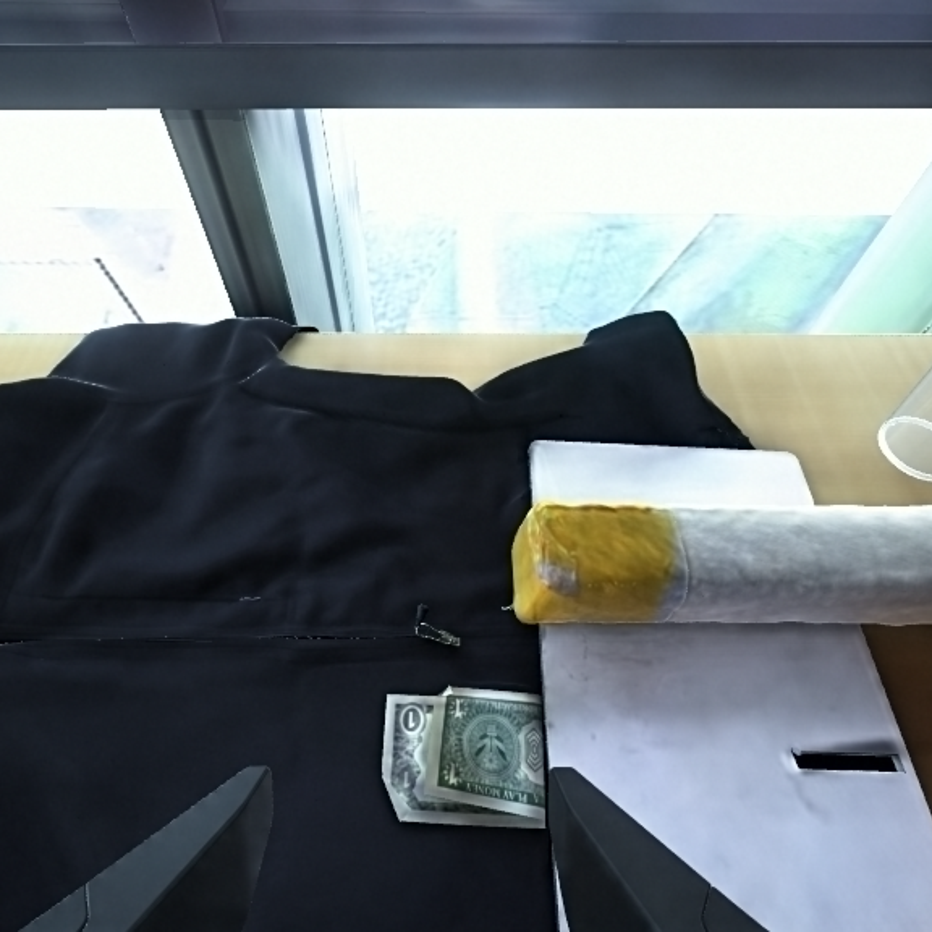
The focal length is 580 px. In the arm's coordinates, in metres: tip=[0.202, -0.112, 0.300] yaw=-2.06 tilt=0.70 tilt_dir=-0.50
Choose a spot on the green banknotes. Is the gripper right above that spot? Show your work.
Green banknotes: at (436, 782)
Where the gripper would land: (425, 831)
Error right in the picture ≈ 0.005 m
Error up in the picture ≈ 0.022 m
Picture right, in the arm's axes = (cos(yaw), sin(yaw)) = (cos(-2.06), sin(-2.06)) = (-0.470, -0.883)
Picture up, in the arm's axes = (-sin(yaw), cos(yaw)) = (0.883, -0.470)
Move = error right · picture right + error up · picture up = 0.005 · (-0.470, -0.883) + 0.022 · (0.883, -0.470) = (0.017, -0.015) m
Goal = tip + move = (0.202, -0.112) + (0.017, -0.015) = (0.219, -0.127) m
Distance to move = √(0.017² + (-0.015)²) = 0.023 m
Lined up (within 0.02 m)? 0.023 ≥ 0.02, so no
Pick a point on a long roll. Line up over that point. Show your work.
Long roll: at (596, 541)
Where the gripper would land: (425, 831)
Error right in the picture ≈ 0.094 m
Error up in the picture ≈ 0.135 m
Picture right, in the arm's axes = (cos(yaw), sin(yaw)) = (cos(-2.06), sin(-2.06)) = (-0.470, -0.883)
Picture up, in the arm's axes = (-sin(yaw), cos(yaw)) = (0.883, -0.470)
Move = error right · picture right + error up · picture up = 0.094 · (-0.470, -0.883) + 0.135 · (0.883, -0.470) = (0.075, -0.146) m
Goal = tip + move = (0.202, -0.112) + (0.075, -0.146) = (0.277, -0.258) m
Distance to move = √(0.075² + (-0.146)²) = 0.164 m
Already lined up (within 0.02 m)? 0.164 ≥ 0.02, so no
